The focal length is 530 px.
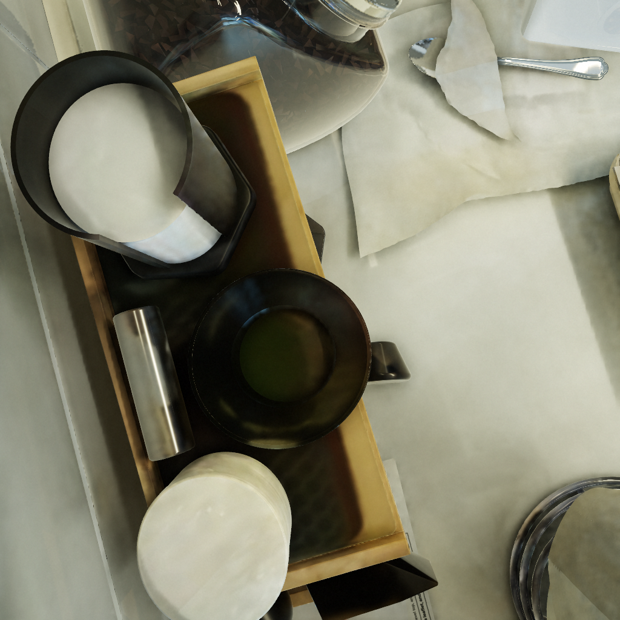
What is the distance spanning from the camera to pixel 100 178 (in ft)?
0.668

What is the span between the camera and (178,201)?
7.91 inches

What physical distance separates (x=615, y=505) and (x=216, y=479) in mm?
284

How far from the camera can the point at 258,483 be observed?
22.5cm

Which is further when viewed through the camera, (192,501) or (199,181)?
(192,501)

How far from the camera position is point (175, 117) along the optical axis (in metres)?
0.202

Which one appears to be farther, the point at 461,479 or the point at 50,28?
the point at 461,479

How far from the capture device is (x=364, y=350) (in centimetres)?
23.9

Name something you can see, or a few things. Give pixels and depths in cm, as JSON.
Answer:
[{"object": "steel grinder", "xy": [149, 387], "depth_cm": 24.2}, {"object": "paper towel holder", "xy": [559, 510], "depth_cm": 41.4}, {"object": "black round container", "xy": [215, 335], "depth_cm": 24.5}, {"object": "metal spoon", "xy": [593, 71], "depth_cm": 44.8}, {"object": "black cylinder holder", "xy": [37, 122], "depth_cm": 19.7}]

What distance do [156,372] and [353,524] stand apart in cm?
11.9

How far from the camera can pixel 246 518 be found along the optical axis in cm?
21.4

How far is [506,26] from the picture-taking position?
45.0 cm

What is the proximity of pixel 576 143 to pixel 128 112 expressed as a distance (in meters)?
0.387

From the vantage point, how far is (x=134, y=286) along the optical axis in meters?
0.267

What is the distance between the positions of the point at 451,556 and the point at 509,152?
0.342 meters

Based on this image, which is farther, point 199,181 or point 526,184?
point 526,184

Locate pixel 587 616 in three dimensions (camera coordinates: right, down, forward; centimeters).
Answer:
(16.7, 18.5, 31.8)

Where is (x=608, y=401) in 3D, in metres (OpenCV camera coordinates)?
(0.247, 0.076, 0.436)
